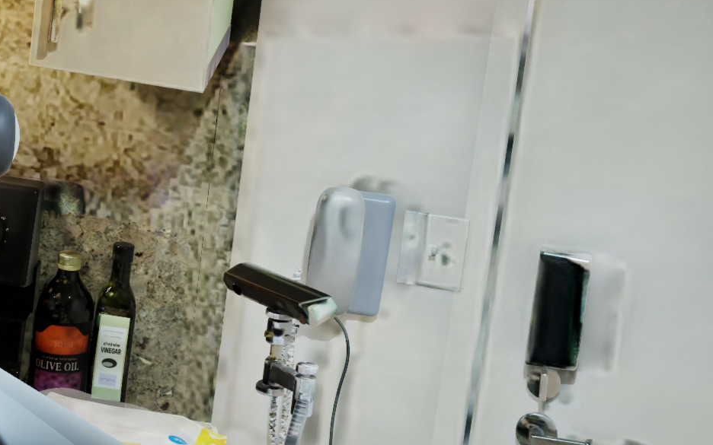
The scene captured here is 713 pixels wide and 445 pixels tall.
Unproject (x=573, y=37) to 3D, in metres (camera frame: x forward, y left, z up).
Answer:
(4.348, -0.309, 0.264)

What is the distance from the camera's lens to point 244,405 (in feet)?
14.913

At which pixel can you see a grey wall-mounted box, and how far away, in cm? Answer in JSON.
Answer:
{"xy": [346, 231], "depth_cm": 438.4}

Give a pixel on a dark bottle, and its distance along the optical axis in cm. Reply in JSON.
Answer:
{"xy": [109, 325], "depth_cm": 442.6}

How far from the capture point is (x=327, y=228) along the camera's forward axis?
14.385 feet

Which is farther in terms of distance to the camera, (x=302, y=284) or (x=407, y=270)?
(x=407, y=270)

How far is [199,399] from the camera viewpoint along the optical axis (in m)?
4.532

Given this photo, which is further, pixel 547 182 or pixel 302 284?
pixel 547 182

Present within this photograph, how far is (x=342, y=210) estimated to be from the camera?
14.364ft

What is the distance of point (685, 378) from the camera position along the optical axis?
4.476 m

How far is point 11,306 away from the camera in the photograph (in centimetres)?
445.9

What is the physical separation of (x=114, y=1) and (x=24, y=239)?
47.9 cm

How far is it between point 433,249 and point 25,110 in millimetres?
625

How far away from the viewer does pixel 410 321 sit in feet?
14.735

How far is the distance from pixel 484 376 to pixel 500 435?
0.095 metres

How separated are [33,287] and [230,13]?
0.504 m

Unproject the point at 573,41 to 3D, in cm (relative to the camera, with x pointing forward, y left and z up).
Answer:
(434.9, -31.1, 25.9)

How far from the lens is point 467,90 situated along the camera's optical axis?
439.0 cm
